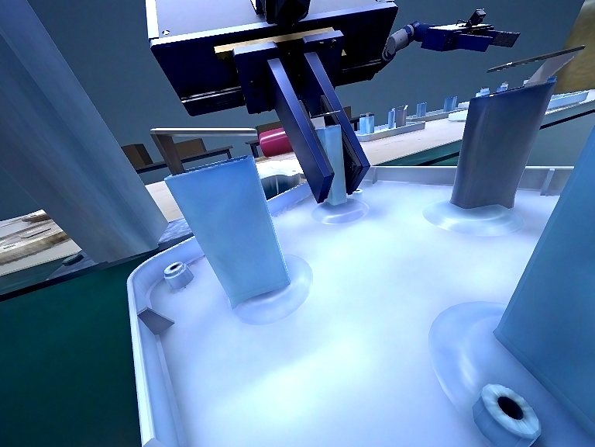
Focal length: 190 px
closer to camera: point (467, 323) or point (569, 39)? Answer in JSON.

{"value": "point (467, 323)"}

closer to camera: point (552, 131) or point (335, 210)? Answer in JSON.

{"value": "point (335, 210)"}

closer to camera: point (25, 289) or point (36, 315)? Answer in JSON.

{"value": "point (36, 315)"}

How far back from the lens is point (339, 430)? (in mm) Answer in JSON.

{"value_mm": 32}

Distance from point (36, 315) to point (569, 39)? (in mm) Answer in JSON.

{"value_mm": 1000}

